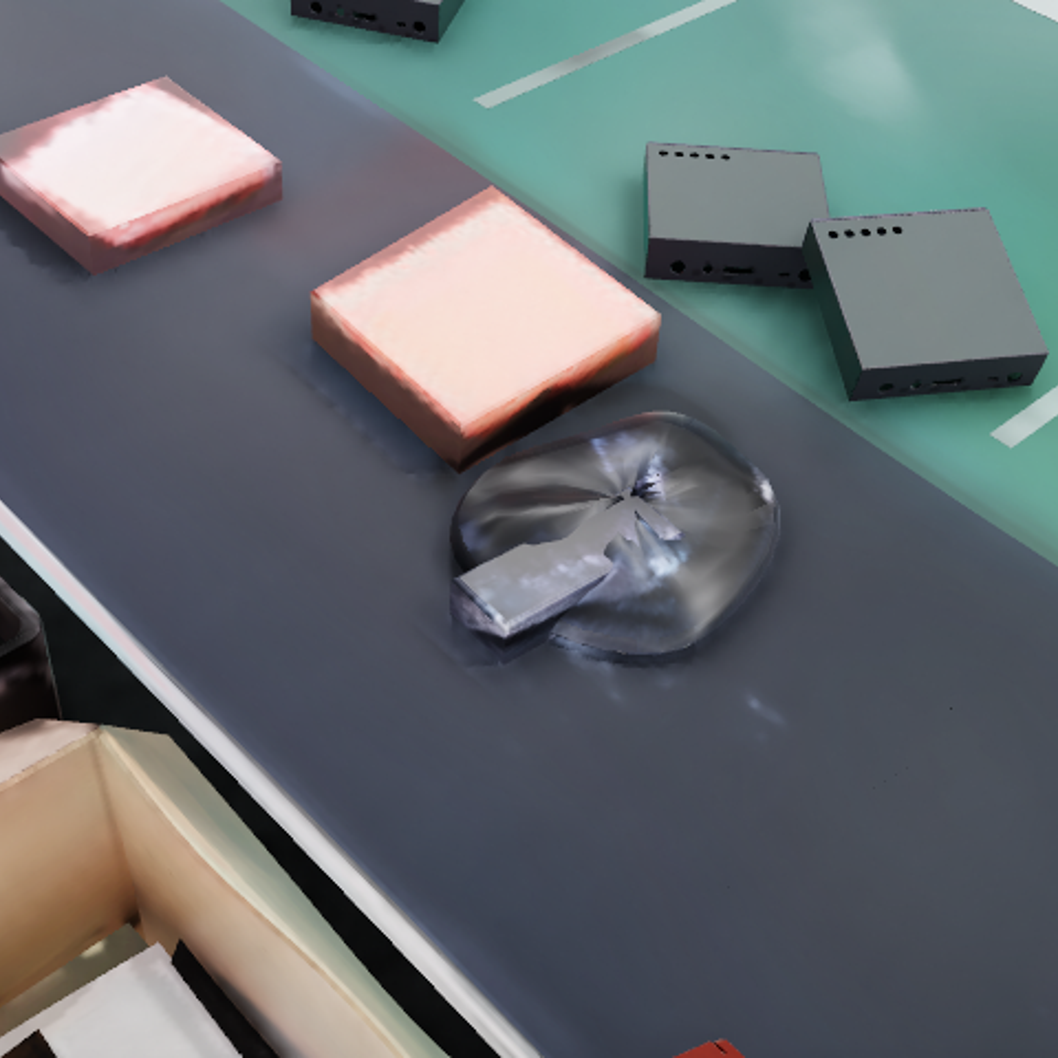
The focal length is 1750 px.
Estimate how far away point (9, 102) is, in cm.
111.4
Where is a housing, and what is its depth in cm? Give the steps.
Pixel: (887, 320)
Edge pixels: (822, 311), (1024, 293)
Size in pixels = sqrt((1024 - 822)^2 + (311 - 293)^2) = 203 px
Physical size: about 11.2 cm
Depth = focal length * physical size / size in pixels = 1750 * 11.2 / 203 = 96.6 cm
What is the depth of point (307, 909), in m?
1.00
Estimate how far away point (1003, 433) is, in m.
0.94
